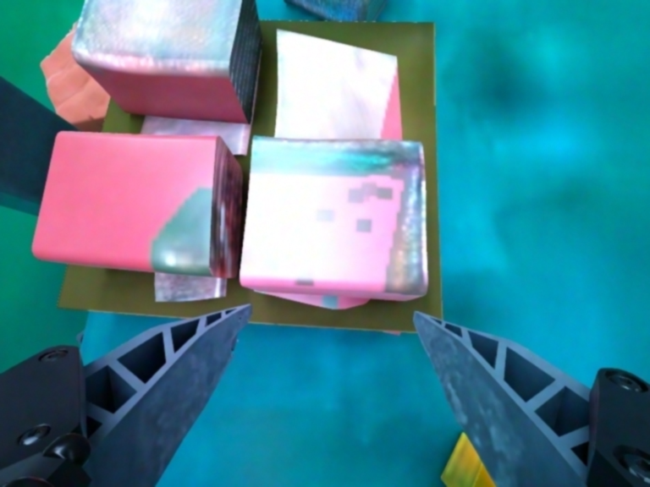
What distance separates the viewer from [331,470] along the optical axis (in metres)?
0.283

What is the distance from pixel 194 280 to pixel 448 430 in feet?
0.978

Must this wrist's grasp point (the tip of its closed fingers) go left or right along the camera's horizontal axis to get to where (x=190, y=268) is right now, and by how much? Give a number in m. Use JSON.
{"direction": "left", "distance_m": 0.095}

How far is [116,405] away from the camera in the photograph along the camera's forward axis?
6.7 centimetres

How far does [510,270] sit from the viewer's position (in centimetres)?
32.1

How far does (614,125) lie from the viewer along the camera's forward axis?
0.356 meters

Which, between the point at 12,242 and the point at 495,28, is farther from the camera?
the point at 12,242

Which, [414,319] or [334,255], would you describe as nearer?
[414,319]

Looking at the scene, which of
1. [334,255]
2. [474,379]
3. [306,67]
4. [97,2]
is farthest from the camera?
[306,67]

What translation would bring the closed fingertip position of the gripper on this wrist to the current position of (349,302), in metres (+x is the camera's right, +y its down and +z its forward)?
(0.019, 0.023, 0.127)

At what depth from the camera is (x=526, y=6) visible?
397mm

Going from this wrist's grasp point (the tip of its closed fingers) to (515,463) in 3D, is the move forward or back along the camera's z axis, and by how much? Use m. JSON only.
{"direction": "back", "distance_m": 0.062}

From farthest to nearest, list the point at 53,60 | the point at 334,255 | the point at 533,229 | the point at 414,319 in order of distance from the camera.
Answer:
the point at 53,60 → the point at 533,229 → the point at 334,255 → the point at 414,319

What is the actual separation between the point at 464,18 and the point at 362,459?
57.7cm

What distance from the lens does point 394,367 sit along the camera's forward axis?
11.89 inches

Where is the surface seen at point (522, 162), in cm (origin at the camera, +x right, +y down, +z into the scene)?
(24.8, -10.2, 34.8)

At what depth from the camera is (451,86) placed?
14.66 inches

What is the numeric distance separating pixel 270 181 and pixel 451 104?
0.986 feet

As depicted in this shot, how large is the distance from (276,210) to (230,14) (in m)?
0.165

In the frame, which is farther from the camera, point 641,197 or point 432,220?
point 641,197

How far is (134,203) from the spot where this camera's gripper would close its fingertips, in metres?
0.168

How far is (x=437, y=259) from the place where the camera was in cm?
25.3

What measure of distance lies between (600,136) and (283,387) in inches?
19.54

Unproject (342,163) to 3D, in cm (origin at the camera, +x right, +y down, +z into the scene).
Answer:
(1.3, -5.8, 20.0)

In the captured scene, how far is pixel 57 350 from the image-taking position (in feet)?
0.195

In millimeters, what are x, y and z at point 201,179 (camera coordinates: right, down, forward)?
(-89, -46, 200)

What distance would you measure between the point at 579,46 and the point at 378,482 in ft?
1.975
